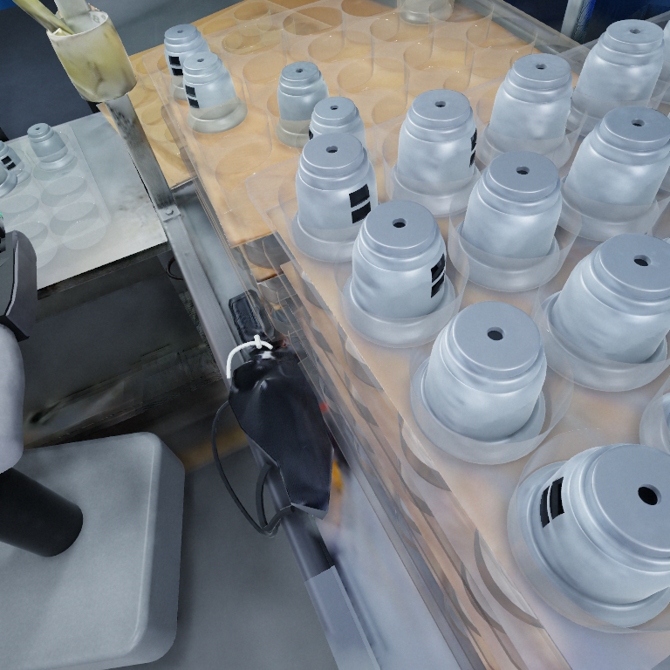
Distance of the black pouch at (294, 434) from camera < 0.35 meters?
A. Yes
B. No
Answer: B. No
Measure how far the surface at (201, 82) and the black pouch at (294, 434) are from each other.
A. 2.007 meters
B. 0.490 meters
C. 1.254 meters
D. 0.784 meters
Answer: B. 0.490 meters
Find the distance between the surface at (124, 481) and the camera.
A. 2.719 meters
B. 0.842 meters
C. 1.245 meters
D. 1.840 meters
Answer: C. 1.245 meters
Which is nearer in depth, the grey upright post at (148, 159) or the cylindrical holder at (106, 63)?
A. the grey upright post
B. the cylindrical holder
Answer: B. the cylindrical holder
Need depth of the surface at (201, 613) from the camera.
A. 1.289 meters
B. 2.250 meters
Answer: A. 1.289 meters
